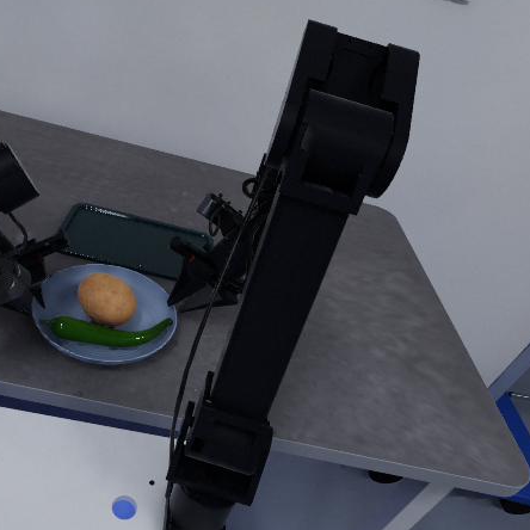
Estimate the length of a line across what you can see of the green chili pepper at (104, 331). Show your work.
Real span ≈ 14.2 cm
Opposite edges: (51, 330), (160, 333)
Span in the image = √((160 − 51)² + (333 − 330)²) = 109 px
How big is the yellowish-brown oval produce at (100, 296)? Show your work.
Real span ≈ 8.6 cm
Opposite edges: (78, 286), (134, 313)
Span in the image = √((134 − 78)² + (313 − 286)²) = 62 px
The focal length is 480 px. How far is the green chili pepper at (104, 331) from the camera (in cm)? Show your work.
Depth = focal length × real span / span in the image = 480 × 14.2 / 109 = 62.5 cm
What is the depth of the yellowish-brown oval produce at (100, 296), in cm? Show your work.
Depth = focal length × real span / span in the image = 480 × 8.6 / 62 = 66.6 cm
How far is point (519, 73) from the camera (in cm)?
103.1
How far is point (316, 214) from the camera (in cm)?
34.1
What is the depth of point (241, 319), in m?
0.378
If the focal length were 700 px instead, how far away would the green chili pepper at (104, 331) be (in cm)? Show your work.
Depth = focal length × real span / span in the image = 700 × 14.2 / 109 = 91.2 cm
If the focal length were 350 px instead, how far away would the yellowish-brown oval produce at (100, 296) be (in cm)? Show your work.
Depth = focal length × real span / span in the image = 350 × 8.6 / 62 = 48.5 cm
